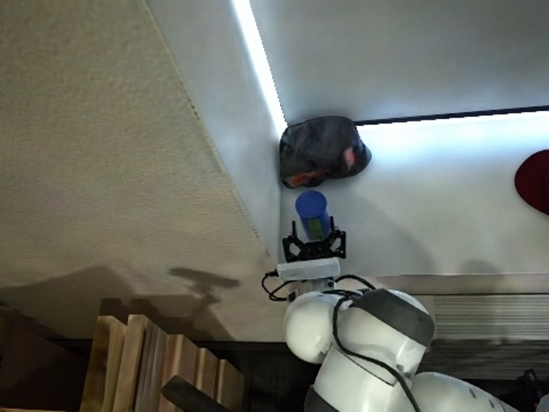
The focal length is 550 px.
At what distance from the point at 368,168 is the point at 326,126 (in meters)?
0.168

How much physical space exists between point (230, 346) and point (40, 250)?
93.7 centimetres

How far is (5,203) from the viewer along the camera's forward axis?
1.185 metres

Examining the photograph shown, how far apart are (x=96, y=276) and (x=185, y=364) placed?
0.398 m

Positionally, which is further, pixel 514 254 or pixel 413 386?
pixel 514 254

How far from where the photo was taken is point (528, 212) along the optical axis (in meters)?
1.388

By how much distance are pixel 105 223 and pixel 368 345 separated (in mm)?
745

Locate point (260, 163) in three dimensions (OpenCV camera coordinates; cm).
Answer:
(-3.4, -10.2, 131.4)

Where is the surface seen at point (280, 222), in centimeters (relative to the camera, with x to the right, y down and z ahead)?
(1.6, 4.5, 150.6)

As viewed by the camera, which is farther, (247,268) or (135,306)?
(135,306)

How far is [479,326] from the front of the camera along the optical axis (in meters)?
1.441

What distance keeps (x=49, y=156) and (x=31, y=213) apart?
274 mm

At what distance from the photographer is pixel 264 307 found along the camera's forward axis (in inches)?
67.08

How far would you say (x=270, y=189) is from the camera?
4.631 feet

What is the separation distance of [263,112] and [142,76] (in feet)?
1.985

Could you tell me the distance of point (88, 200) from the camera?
1.155 metres

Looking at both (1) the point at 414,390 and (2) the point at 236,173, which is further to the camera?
(2) the point at 236,173

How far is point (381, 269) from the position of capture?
1388 millimetres

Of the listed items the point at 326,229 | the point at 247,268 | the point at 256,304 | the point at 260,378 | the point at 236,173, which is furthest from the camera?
the point at 260,378

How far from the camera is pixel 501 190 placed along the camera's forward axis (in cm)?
142.9

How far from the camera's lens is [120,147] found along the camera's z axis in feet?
3.183

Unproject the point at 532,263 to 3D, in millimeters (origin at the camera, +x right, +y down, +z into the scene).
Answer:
(597, 134, 1326)

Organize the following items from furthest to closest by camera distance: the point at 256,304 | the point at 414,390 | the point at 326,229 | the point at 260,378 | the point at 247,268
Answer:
the point at 260,378
the point at 256,304
the point at 247,268
the point at 326,229
the point at 414,390
